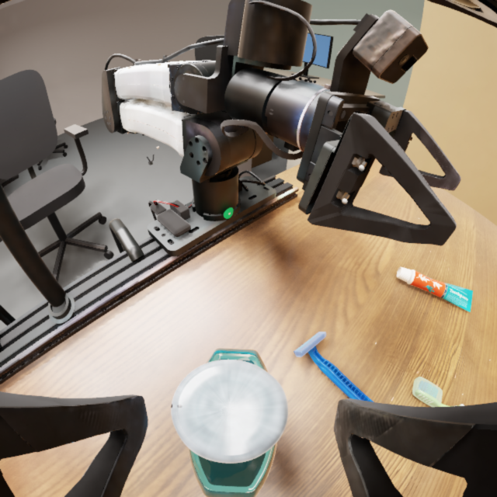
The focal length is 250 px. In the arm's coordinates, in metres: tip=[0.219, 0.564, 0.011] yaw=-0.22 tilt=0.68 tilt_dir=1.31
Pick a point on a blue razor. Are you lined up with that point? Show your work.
Blue razor: pixel (328, 370)
Where the gripper would land if it went straight down: (238, 426)
Error right in the picture ≈ 0.086 m
Error up in the picture ≈ 0.059 m
Picture right, in the arm's axes = (cos(yaw), sin(yaw)) = (cos(-0.22), sin(-0.22)) = (0.976, -0.218)
Picture up, in the arm's axes = (-sin(yaw), cos(yaw)) = (0.218, 0.976)
Move = error right * picture right + error up * picture up = 0.086 * (0.976, -0.218) + 0.059 * (0.218, 0.976) = (0.097, 0.039) m
Target = tip + move = (0.219, 0.564) + (0.097, 0.039) = (0.316, 0.603) m
Length of the move = sqrt(0.097^2 + 0.039^2) = 0.105 m
Lined up (within 0.02 m)? 0.105 >= 0.02, so no
